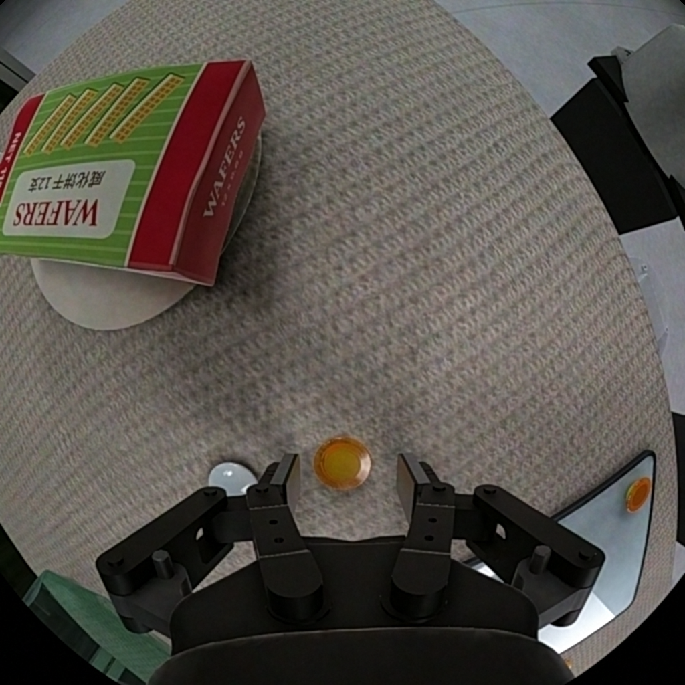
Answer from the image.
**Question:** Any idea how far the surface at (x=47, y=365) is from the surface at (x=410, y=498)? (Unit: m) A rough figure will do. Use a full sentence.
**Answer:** The surface at (x=47, y=365) and the surface at (x=410, y=498) are 0.24 m apart.

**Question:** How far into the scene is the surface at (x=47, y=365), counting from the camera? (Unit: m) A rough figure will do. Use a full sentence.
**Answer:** The surface at (x=47, y=365) lies at roughly 0.17 m from the camera.

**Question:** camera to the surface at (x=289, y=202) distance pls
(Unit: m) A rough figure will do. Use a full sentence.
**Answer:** Seen from the camera, the surface at (x=289, y=202) lies at a depth of 0.16 m.

